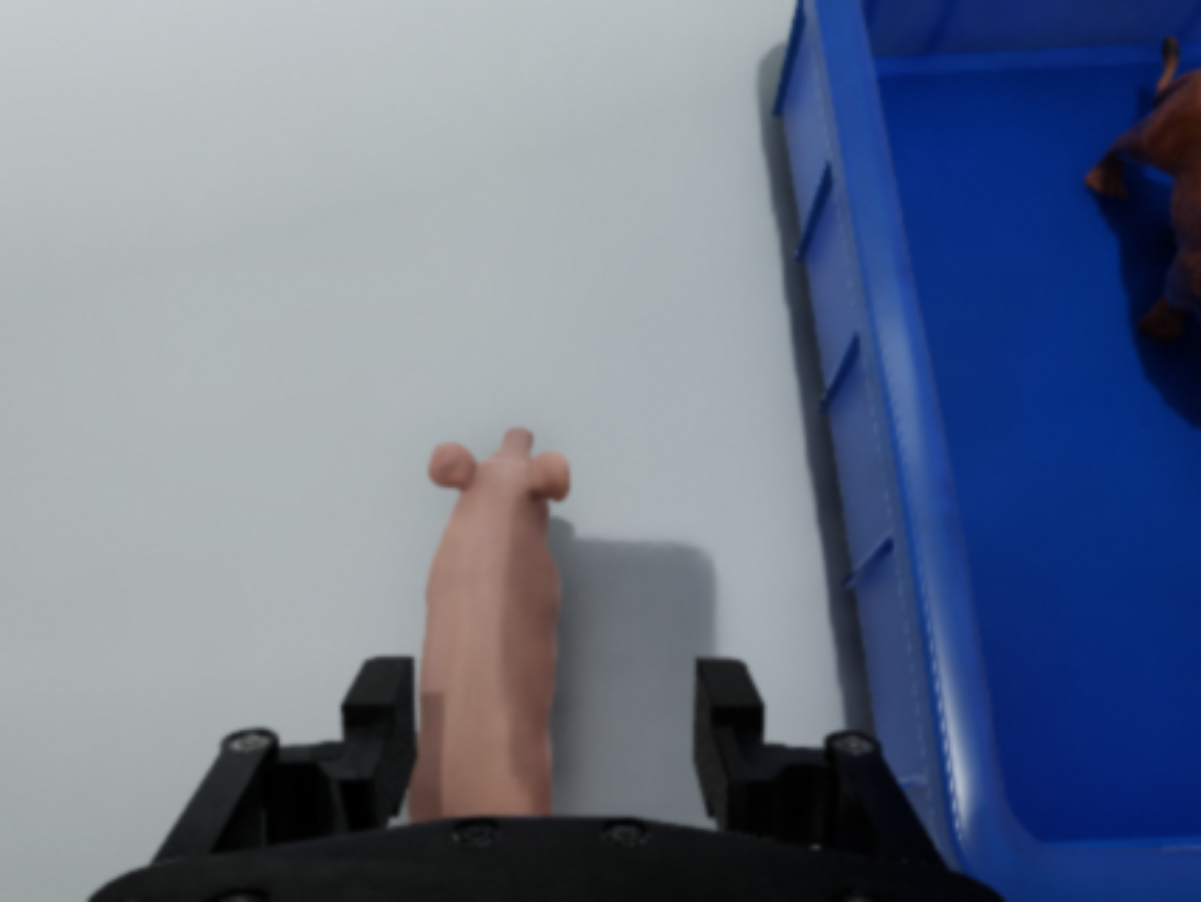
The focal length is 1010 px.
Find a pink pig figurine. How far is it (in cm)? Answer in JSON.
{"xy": [508, 689], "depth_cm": 20.0}
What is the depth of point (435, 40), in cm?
31.9
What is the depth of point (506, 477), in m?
0.217
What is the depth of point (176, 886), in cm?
10.0
